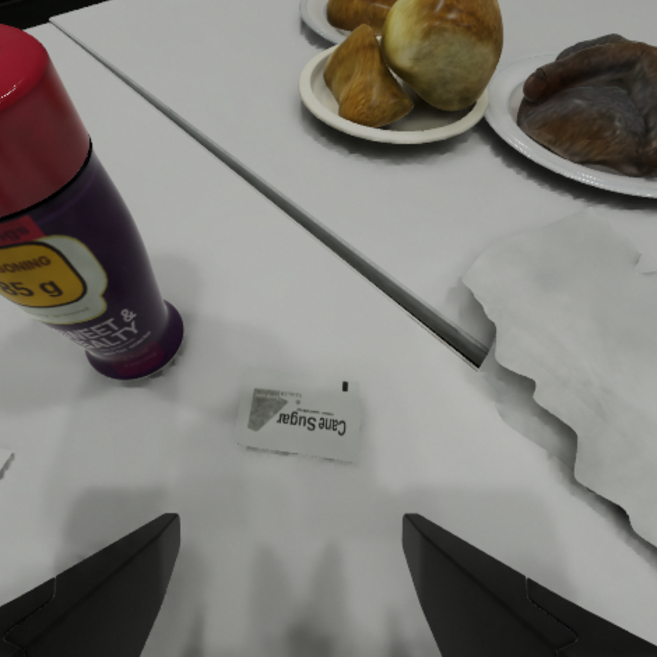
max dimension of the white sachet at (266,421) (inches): 2
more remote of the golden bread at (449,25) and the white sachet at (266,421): golden bread
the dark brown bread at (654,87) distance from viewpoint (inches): 9
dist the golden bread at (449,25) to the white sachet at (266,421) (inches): 10
